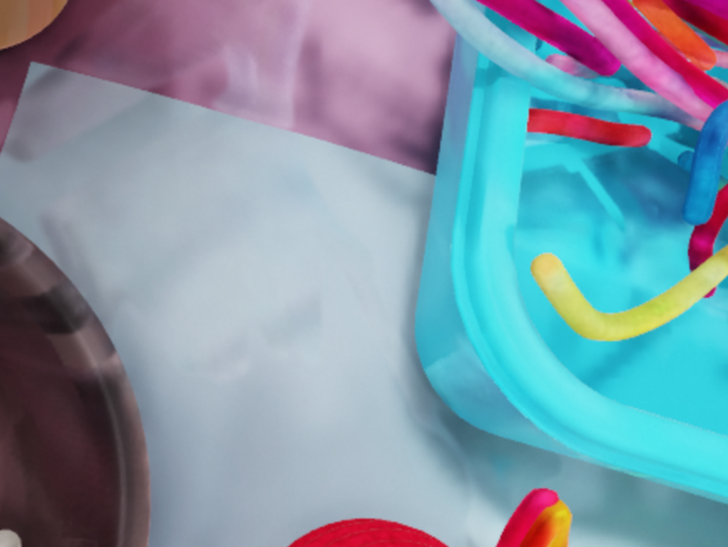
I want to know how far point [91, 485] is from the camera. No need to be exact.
About 6 in from the camera.
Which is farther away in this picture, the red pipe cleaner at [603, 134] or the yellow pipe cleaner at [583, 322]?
It's the red pipe cleaner.
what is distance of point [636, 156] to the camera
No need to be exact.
It's roughly 12 in from the lens.
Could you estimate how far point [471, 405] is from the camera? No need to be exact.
Around 8 in.
